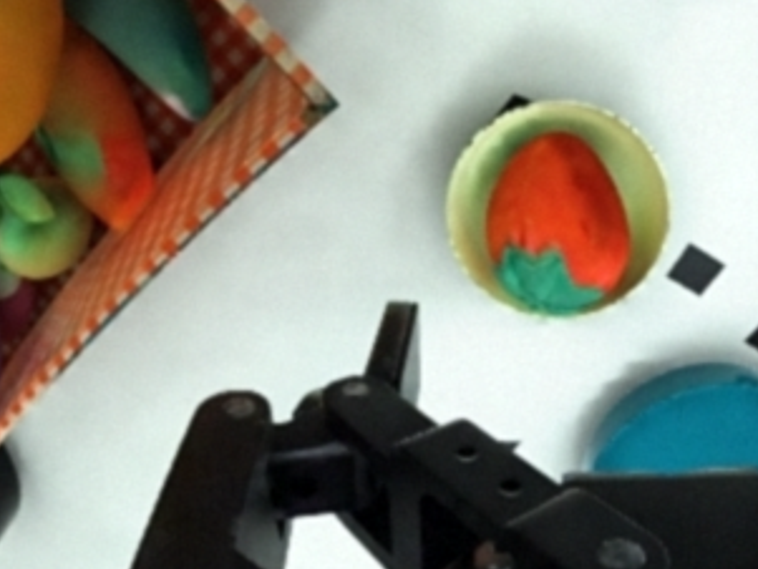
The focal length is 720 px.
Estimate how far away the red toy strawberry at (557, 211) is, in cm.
25.0
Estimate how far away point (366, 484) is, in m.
0.117
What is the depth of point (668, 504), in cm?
9.2
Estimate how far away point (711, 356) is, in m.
0.307
